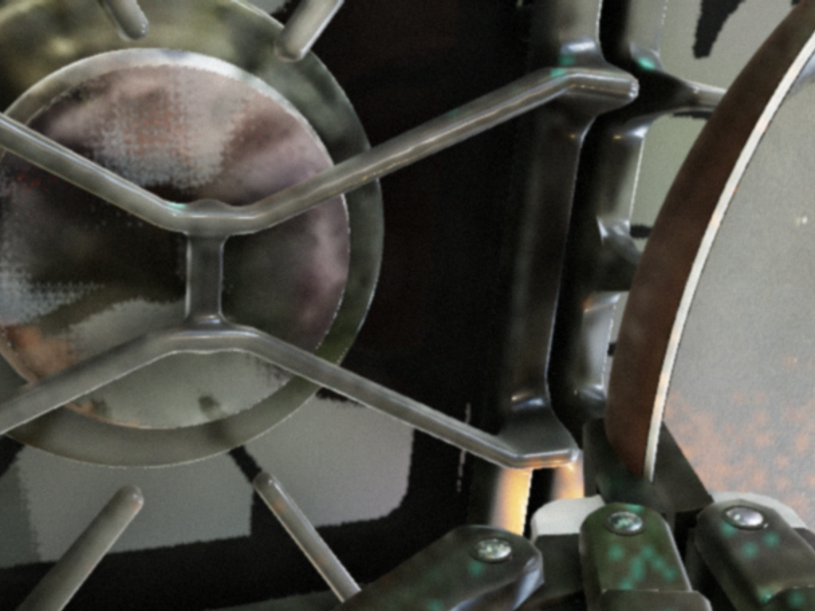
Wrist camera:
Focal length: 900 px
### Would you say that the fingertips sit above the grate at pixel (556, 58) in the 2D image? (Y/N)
N.

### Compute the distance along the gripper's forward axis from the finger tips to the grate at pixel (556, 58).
4.2 in.

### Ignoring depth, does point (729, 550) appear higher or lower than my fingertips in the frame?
Lower.

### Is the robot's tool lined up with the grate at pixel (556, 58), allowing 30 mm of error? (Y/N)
N.

